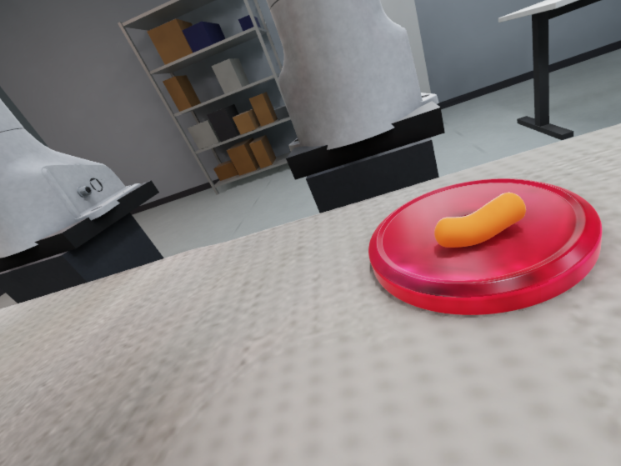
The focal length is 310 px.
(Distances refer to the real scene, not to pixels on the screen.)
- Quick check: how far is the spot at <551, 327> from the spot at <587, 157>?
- Around 13.7 cm.
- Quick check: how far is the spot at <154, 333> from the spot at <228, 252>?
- Around 7.9 cm.
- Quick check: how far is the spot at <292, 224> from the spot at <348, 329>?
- Around 13.2 cm.
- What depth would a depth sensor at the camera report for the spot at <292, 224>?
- I'd say 24.8 cm.
